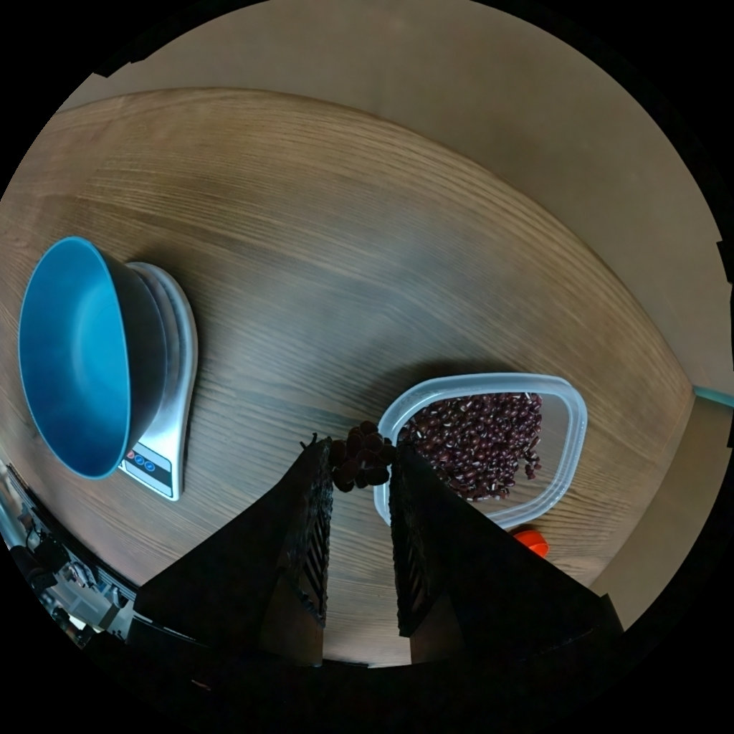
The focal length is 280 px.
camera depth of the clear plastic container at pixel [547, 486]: 18 centimetres
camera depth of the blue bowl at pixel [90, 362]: 16 centimetres
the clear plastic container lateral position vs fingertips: right: 15 centimetres
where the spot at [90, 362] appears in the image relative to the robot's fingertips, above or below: above
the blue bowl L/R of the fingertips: left
